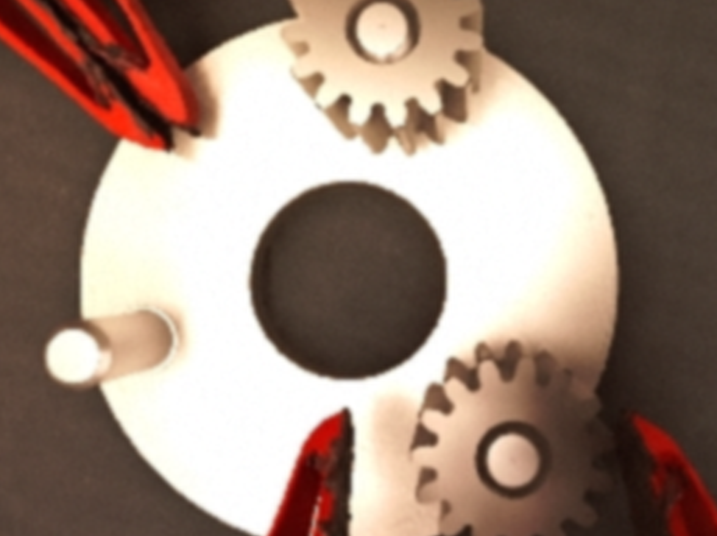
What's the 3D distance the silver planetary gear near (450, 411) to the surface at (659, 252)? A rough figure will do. 0.07 m
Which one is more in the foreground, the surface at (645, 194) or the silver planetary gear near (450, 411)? The silver planetary gear near (450, 411)
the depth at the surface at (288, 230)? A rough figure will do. 0.15 m
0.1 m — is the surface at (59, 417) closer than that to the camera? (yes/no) No
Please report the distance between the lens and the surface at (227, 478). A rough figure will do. 0.14 m
